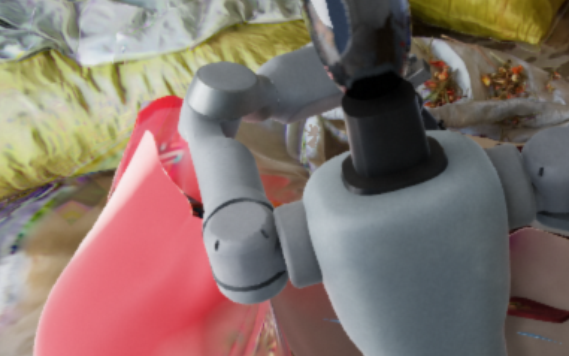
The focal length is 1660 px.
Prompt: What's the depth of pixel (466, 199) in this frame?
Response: 2.08 m

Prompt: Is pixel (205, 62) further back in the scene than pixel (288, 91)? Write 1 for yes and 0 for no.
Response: 1

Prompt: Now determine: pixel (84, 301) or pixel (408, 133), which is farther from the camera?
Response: pixel (84, 301)

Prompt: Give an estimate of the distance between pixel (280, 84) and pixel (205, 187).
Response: 0.32 m

